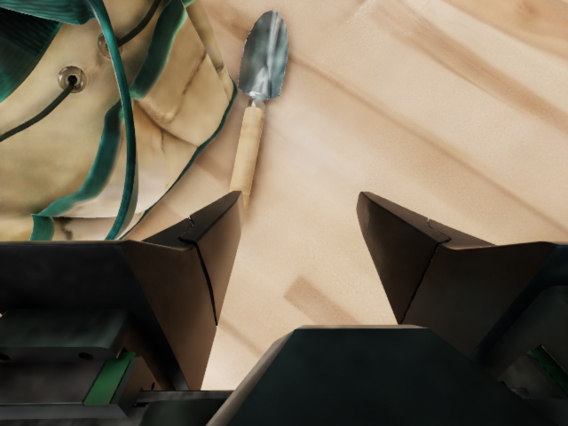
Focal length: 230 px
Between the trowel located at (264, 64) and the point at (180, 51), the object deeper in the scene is the trowel located at (264, 64).
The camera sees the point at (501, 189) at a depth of 6.8 inches.
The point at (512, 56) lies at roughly 7.0 inches from the camera.
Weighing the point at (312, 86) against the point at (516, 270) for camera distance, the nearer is the point at (516, 270).
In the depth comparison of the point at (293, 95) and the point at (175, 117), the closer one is the point at (175, 117).
